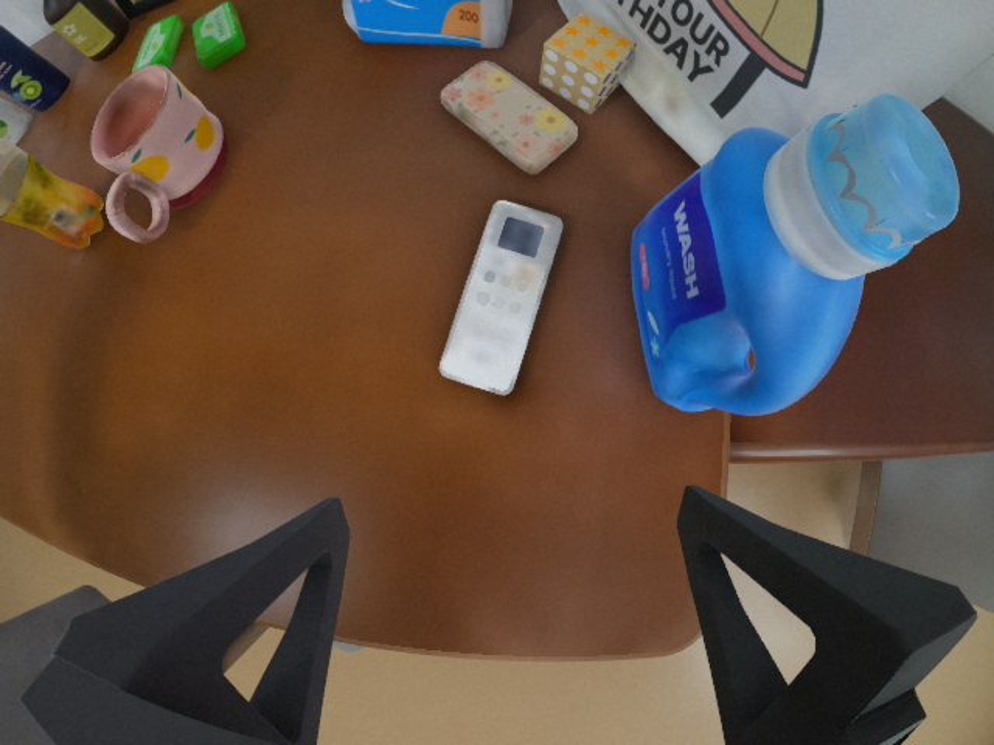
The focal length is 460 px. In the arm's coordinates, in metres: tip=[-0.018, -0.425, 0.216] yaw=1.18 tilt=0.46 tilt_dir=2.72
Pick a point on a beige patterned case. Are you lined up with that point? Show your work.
Beige patterned case: pixel (533, 143)
Where the gripper would land: (503, 432)
Error right in the image ≈ 0.030 m
Error up in the image ≈ 0.215 m
Image right, in the arm's axes = (cos(yaw), sin(yaw)) = (cos(1.18), sin(1.18)) = (0.381, 0.925)
Image up, in the arm's axes = (-sin(yaw), cos(yaw)) = (-0.925, 0.381)
Move = error right · image right + error up · image up = 0.030 · (0.381, 0.925) + 0.215 · (-0.925, 0.381) = (-0.187, 0.110) m
Goal = tip + move = (-0.018, -0.425) + (-0.187, 0.110) = (-0.205, -0.315) m
Length of the move = √((-0.187)² + 0.110²) = 0.217 m
Lined up (within 0.02 m)? 0.217 ≥ 0.02, so no
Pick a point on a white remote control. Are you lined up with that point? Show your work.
White remote control: pixel (479, 326)
Where the gripper would land: (503, 432)
Error right in the image ≈ -0.015 m
Error up in the image ≈ 0.075 m
Image right, in the arm's axes = (cos(yaw), sin(yaw)) = (cos(1.18), sin(1.18)) = (0.381, 0.925)
Image up, in the arm's axes = (-sin(yaw), cos(yaw)) = (-0.925, 0.381)
Move = error right · image right + error up · image up = -0.015 · (0.381, 0.925) + 0.075 · (-0.925, 0.381) = (-0.075, 0.015) m
Goal = tip + move = (-0.018, -0.425) + (-0.075, 0.015) = (-0.093, -0.410) m
Length of the move = √((-0.075)² + 0.015²) = 0.076 m
Lined up (within 0.02 m)? 0.076 ≥ 0.02, so no
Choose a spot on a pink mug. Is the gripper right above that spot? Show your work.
Pink mug: pixel (157, 137)
Where the gripper would land: (503, 432)
Error right in the image ≈ -0.257 m
Error up in the image ≈ 0.230 m
Image right, in the arm's axes = (cos(yaw), sin(yaw)) = (cos(1.18), sin(1.18)) = (0.381, 0.925)
Image up, in the arm's axes = (-sin(yaw), cos(yaw)) = (-0.925, 0.381)
Move = error right · image right + error up · image up = -0.257 · (0.381, 0.925) + 0.230 · (-0.925, 0.381) = (-0.311, -0.150) m
Goal = tip + move = (-0.018, -0.425) + (-0.311, -0.150) = (-0.329, -0.575) m
Length of the move = √((-0.311)² + (-0.150)²) = 0.345 m
Lined up (within 0.02 m)? 0.345 ≥ 0.02, so no
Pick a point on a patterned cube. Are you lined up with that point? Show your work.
Patterned cube: pixel (592, 48)
Where the gripper would land: (503, 432)
Error right in the image ≈ 0.079 m
Error up in the image ≈ 0.287 m
Image right, in the arm's axes = (cos(yaw), sin(yaw)) = (cos(1.18), sin(1.18)) = (0.381, 0.925)
Image up, in the arm's axes = (-sin(yaw), cos(yaw)) = (-0.925, 0.381)
Move = error right · image right + error up · image up = 0.079 · (0.381, 0.925) + 0.287 · (-0.925, 0.381) = (-0.235, 0.182) m
Goal = tip + move = (-0.018, -0.425) + (-0.235, 0.182) = (-0.253, -0.243) m
Length of the move = √((-0.235)² + 0.182²) = 0.297 m
Lined up (within 0.02 m)? 0.297 ≥ 0.02, so no
